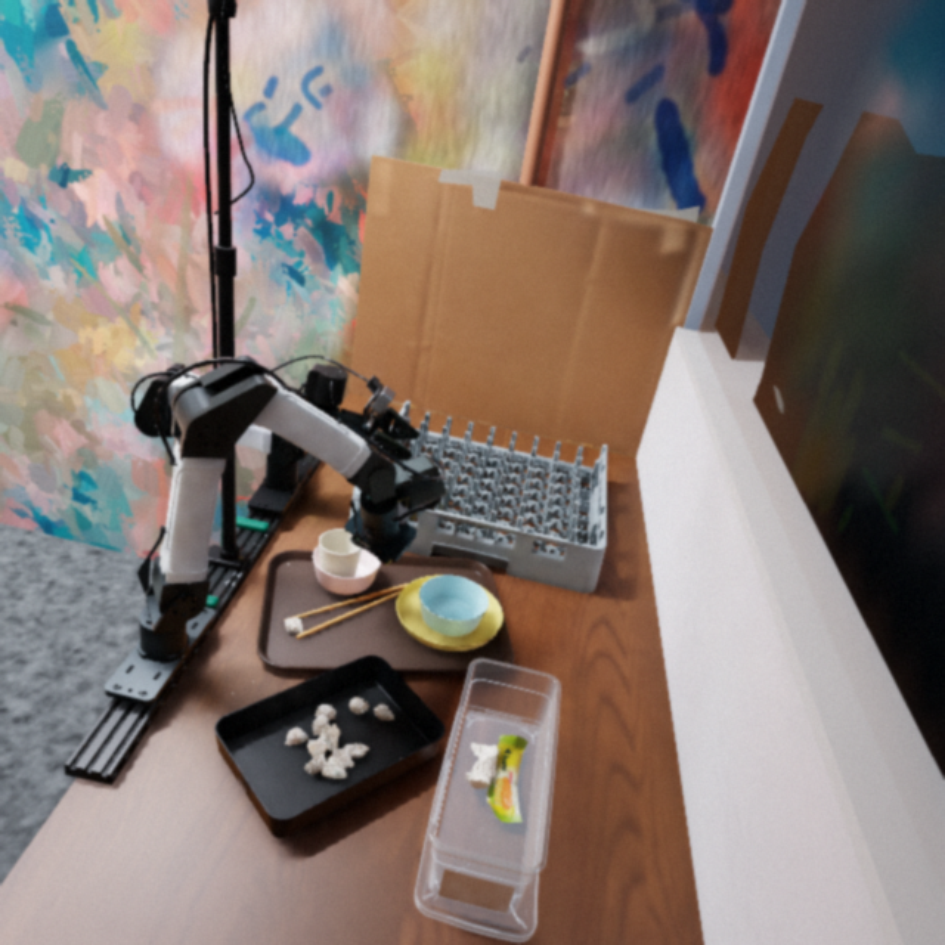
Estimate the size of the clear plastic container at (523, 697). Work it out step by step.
True size ≈ 32.4 cm
Opposite edges: (473, 906), (528, 668)
Size in pixels = √((528 − 473)² + (906 − 668)²) = 244 px
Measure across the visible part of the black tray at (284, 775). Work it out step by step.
True size ≈ 27.5 cm
Opposite edges: (240, 784), (413, 690)
Size in pixels = √((413 − 240)² + (784 − 690)²) = 197 px
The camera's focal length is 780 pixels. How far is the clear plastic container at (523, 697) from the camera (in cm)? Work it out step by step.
Depth = focal length × true size ÷ size in pixels = 780 × 32.4 ÷ 244 = 103.6 cm
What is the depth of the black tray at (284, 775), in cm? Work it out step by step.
Depth = focal length × true size ÷ size in pixels = 780 × 27.5 ÷ 197 = 108.9 cm
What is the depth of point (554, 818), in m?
1.031
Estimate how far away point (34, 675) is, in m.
2.039
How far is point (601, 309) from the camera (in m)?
1.882
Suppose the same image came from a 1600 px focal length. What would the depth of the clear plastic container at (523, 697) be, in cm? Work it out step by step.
Depth = focal length × true size ÷ size in pixels = 1600 × 32.4 ÷ 244 = 212.5 cm
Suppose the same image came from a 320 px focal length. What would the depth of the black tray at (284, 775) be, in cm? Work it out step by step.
Depth = focal length × true size ÷ size in pixels = 320 × 27.5 ÷ 197 = 44.7 cm
